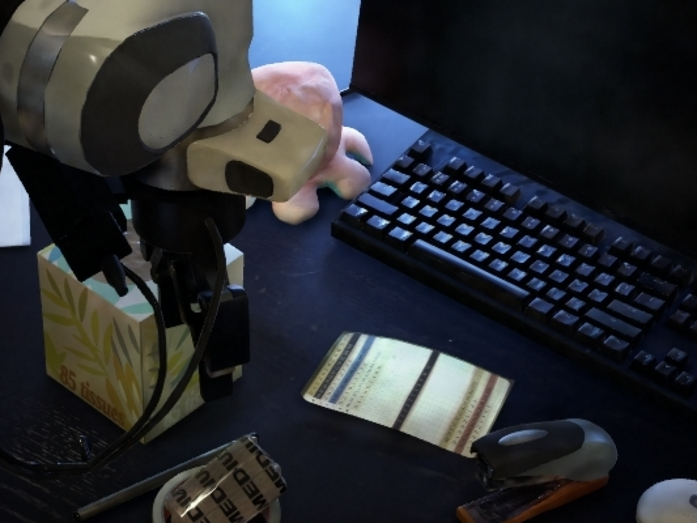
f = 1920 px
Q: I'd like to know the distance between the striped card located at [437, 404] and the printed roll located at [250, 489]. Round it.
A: 0.2 m
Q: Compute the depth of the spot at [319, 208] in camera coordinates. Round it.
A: 1.7 m
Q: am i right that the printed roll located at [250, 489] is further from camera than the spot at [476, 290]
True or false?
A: false
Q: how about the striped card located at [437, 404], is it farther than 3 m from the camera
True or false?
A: false
